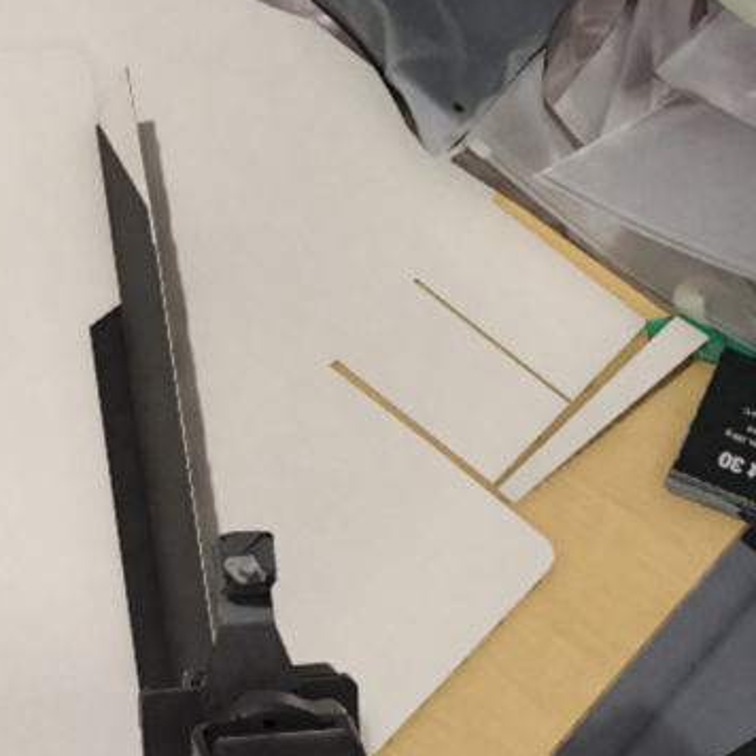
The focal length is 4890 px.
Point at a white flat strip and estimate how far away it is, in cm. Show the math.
Position in the image: (689, 338)
Endpoints: (509, 499), (692, 327)
Size in pixels = sqrt((692 - 509)^2 + (499 - 327)^2) = 251 px
True size ≈ 13.5 cm
Distance from the camera = focal length * true size / size in pixels = 4890 * 13.5 / 251 = 263.0 cm
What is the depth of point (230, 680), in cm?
225.4
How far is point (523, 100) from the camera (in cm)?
251.2
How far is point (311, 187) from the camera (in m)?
2.548
